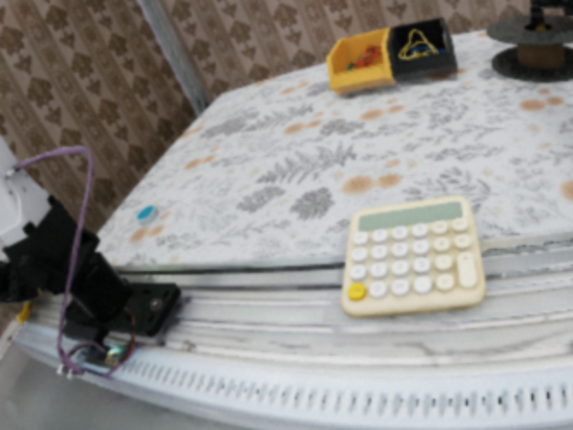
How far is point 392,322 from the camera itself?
289mm

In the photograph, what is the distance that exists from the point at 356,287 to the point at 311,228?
0.126m

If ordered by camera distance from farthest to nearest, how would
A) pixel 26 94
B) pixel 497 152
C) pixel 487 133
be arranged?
1. pixel 26 94
2. pixel 487 133
3. pixel 497 152

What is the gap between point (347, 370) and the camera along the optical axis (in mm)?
271

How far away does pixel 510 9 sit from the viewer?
2.255 ft

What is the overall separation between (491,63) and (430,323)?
559 mm

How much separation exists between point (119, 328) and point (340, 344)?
24.6 cm

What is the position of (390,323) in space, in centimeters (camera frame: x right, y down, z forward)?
(8.6, 9.0, 28.8)

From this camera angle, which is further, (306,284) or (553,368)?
(306,284)

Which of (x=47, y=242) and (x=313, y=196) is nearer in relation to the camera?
(x=47, y=242)

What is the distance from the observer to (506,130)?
419 mm

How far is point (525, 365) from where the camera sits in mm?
210

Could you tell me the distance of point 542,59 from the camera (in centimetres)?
48.6

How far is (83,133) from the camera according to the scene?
0.738 meters

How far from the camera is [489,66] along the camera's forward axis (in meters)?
0.579

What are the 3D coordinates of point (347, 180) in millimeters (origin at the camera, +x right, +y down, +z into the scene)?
(79, -44, 469)

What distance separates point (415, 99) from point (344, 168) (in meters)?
0.208
